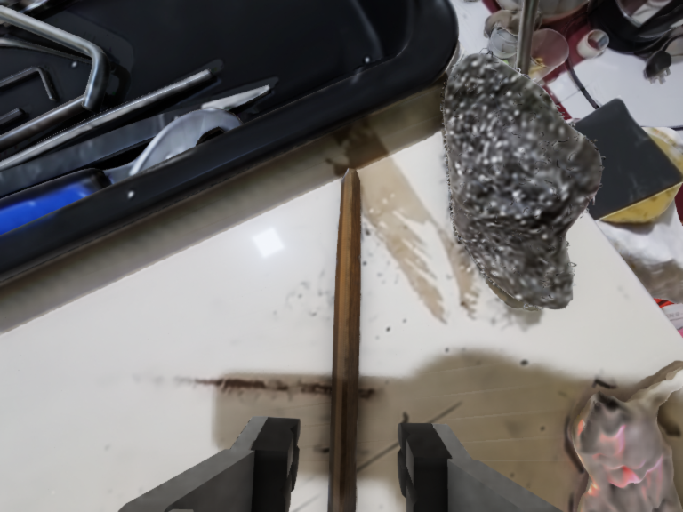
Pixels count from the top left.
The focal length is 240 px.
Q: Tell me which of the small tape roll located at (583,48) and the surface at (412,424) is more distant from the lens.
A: the small tape roll located at (583,48)
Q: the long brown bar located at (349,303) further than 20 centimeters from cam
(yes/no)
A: no
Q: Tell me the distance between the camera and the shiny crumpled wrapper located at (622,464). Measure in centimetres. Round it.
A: about 11 centimeters
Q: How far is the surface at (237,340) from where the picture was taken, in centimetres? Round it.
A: about 13 centimeters
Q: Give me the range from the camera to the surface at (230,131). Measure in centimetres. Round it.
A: about 10 centimeters
